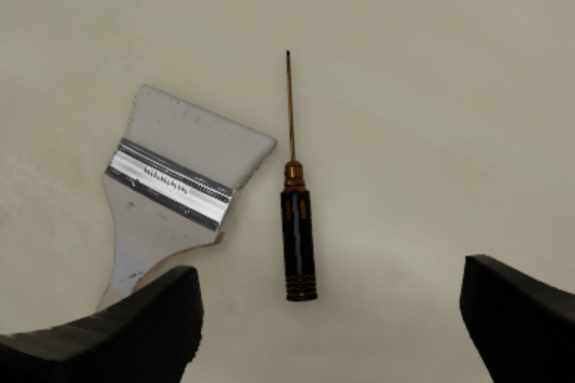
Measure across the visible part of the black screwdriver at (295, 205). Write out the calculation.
Real size ≈ 14.2 cm
Edges: (286, 79), (302, 301)
Size in pixels = √((302 − 286)² + (301 − 79)²) = 223 px
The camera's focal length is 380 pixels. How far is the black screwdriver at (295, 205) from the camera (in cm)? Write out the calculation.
Depth = focal length × real size / size in pixels = 380 × 14.2 / 223 = 24.2 cm
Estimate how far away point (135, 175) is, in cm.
22.8
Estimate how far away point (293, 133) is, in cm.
24.4
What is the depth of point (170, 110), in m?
0.241
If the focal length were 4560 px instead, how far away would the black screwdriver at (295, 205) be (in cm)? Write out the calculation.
Depth = focal length × real size / size in pixels = 4560 × 14.2 / 223 = 290.4 cm
